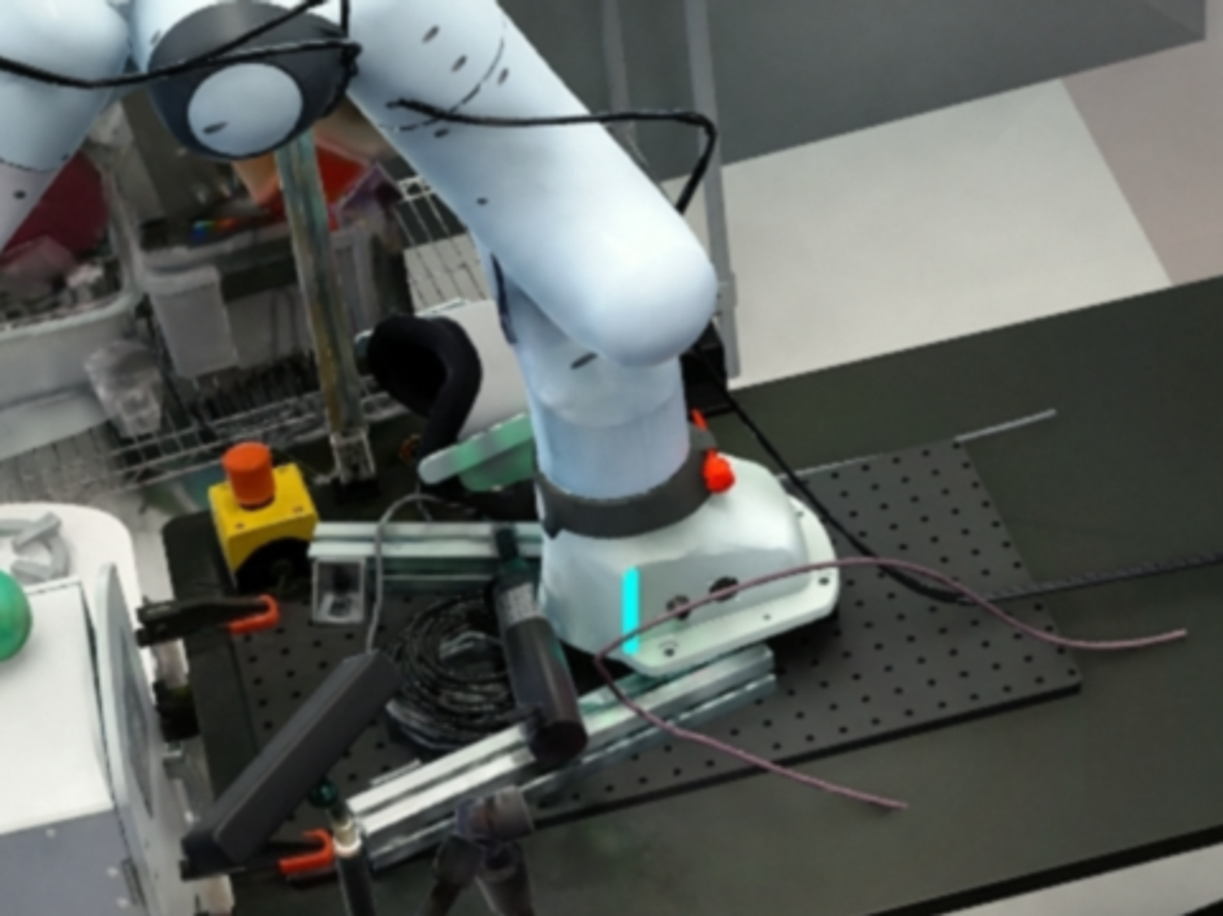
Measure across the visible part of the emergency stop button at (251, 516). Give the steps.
Physical size ≈ 7.6 cm
Endpoints: (216, 528), (310, 499)
Size in pixels = sqrt((310 - 216)^2 + (528 - 499)^2) = 98 px
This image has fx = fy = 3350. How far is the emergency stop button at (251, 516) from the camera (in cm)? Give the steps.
Distance from the camera = focal length * physical size / size in pixels = 3350 * 7.6 / 98 = 259.8 cm
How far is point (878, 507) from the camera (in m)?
2.64
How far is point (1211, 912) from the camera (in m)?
2.33
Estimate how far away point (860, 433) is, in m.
2.73
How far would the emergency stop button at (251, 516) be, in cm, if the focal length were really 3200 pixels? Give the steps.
Distance from the camera = focal length * physical size / size in pixels = 3200 * 7.6 / 98 = 248.2 cm
